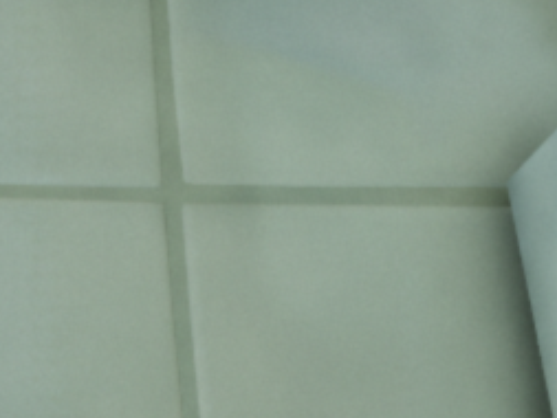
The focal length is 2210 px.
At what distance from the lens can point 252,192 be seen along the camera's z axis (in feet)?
1.307

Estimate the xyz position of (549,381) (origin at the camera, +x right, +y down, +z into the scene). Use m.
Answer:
(0.049, 0.031, 0.397)

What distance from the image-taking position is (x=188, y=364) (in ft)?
1.256

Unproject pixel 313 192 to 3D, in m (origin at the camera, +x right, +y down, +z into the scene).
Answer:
(0.006, -0.003, 0.402)

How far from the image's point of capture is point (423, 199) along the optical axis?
40.9 centimetres

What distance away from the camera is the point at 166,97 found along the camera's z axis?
40.0 centimetres

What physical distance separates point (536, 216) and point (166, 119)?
0.070 metres

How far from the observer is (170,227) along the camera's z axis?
391 mm

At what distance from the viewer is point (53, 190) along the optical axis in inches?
15.21

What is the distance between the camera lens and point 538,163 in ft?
1.321

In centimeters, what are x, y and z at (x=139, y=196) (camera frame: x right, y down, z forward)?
(-2.4, -0.2, 39.1)

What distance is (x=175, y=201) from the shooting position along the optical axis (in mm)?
393

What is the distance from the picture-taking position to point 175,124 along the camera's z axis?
39.8 centimetres
